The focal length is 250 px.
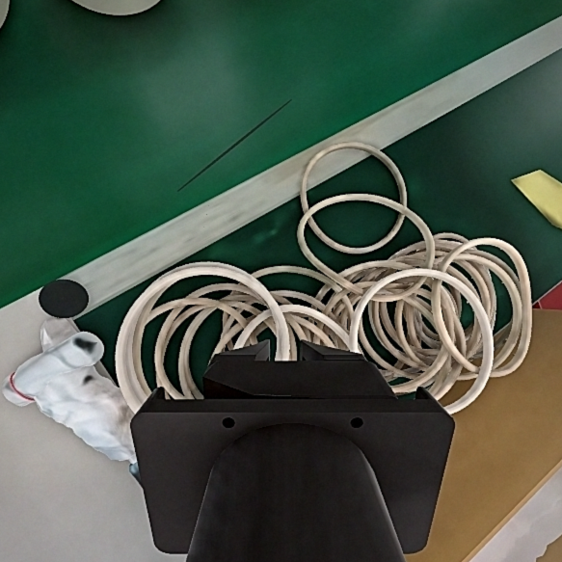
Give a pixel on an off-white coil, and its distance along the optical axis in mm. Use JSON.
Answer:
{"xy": [266, 296], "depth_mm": 212}

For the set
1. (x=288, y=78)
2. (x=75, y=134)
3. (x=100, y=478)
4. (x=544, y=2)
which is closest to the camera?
(x=100, y=478)

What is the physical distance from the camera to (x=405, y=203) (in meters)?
0.324

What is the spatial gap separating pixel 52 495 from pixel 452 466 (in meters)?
0.388

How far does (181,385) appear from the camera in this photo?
25.1 centimetres

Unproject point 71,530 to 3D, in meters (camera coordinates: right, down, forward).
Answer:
(-0.205, 0.248, 0.226)

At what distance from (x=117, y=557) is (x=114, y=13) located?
1.864ft

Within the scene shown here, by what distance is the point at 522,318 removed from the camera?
274 mm

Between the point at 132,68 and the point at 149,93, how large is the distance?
1.24 inches

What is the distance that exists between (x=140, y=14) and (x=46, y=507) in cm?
52.5

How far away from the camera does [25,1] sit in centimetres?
27.8

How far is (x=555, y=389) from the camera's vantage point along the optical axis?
0.791 feet

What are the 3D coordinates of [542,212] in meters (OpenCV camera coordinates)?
(0.383, -0.094, 0.373)

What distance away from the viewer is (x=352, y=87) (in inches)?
13.44

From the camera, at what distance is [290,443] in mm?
67

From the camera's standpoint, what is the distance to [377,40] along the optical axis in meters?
0.356

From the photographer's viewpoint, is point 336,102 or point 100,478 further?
point 336,102

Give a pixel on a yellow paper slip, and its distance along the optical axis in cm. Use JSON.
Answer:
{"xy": [548, 202], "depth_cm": 37.7}
